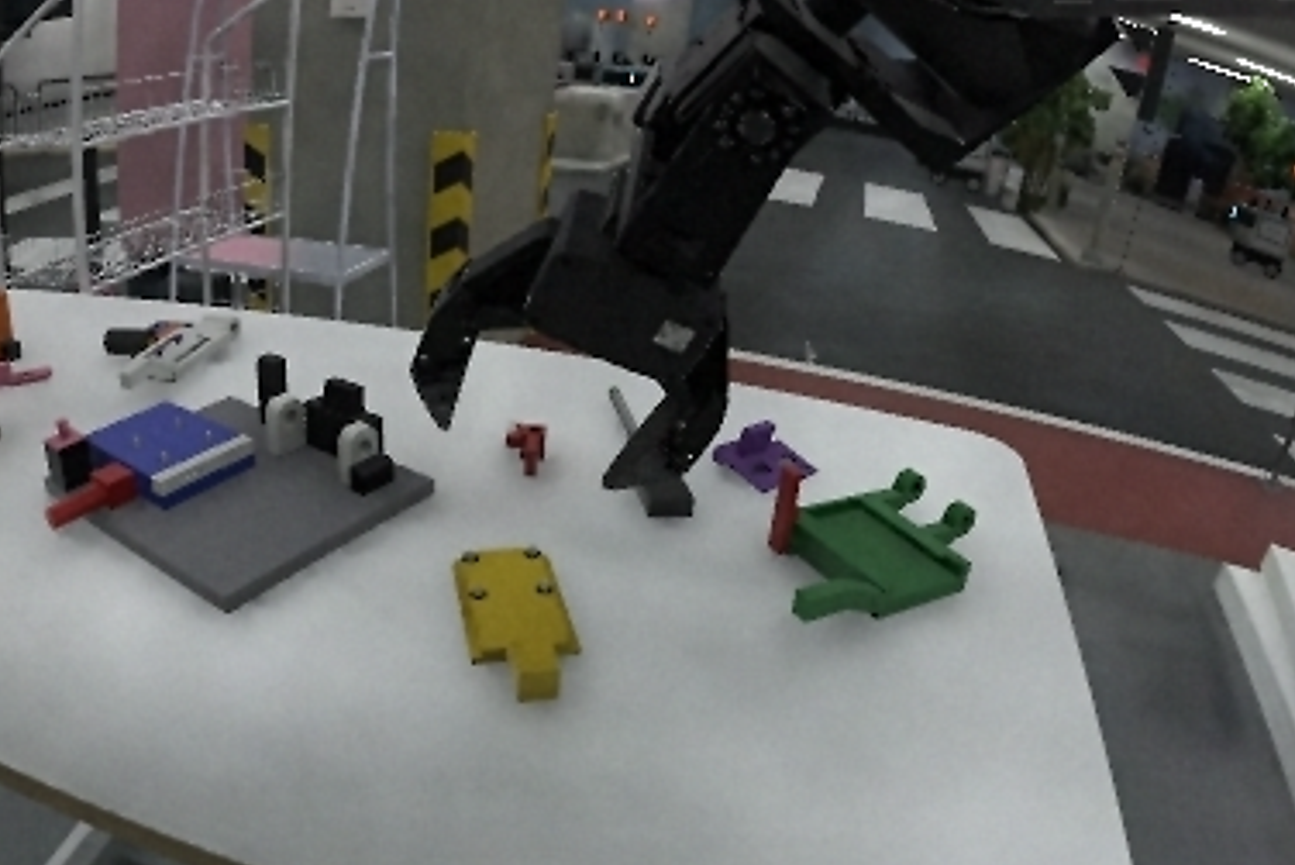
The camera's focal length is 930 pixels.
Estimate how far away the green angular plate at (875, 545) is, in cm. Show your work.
True size: about 11.3 cm
Opposite edges: (768, 543), (950, 548)
Apparent size = sqrt((950 - 768)^2 + (548 - 543)^2) = 182 px
Distance = focal length * true size / apparent size = 930 * 11.3 / 182 = 57.7 cm
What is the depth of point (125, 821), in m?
0.323
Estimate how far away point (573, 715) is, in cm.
42.9
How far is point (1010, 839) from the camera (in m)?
0.400
